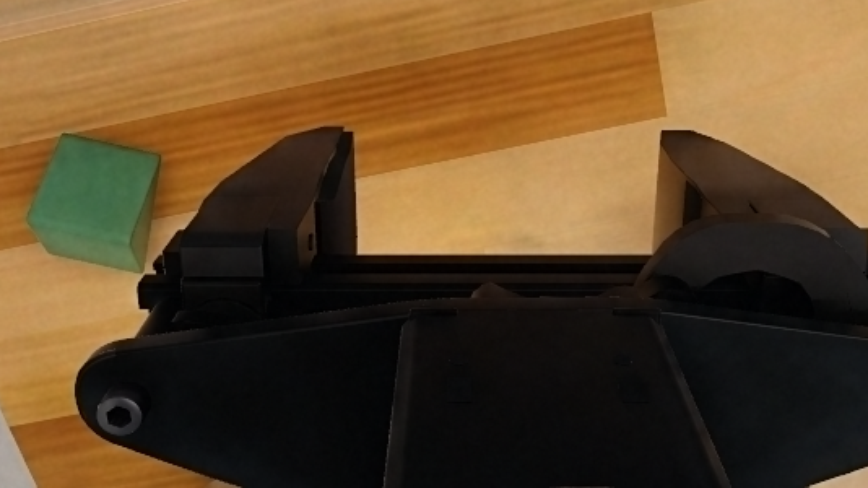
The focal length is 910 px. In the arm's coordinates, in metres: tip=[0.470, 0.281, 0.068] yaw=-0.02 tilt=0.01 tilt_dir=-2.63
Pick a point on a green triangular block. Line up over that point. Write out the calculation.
Green triangular block: pixel (99, 181)
Where the gripper would land: (490, 63)
Error right in the image ≈ -0.109 m
Error up in the image ≈ -0.032 m
Image right, in the arm's axes = (cos(yaw), sin(yaw)) = (cos(-0.02), sin(-0.02)) = (1.000, -0.020)
Image up, in the arm's axes = (-sin(yaw), cos(yaw)) = (0.020, 1.000)
Move = error right * image right + error up * image up = -0.109 * (1.000, -0.020) + (-0.032) * (0.020, 1.000) = (-0.110, -0.030) m
Target = tip + move = (0.470, 0.281) + (-0.110, -0.030) = (0.360, 0.251) m
Distance to move = sqrt((-0.110)^2 + (-0.030)^2) = 0.114 m
Lined up already (within 0.02 m)? 0.114 >= 0.02, so no
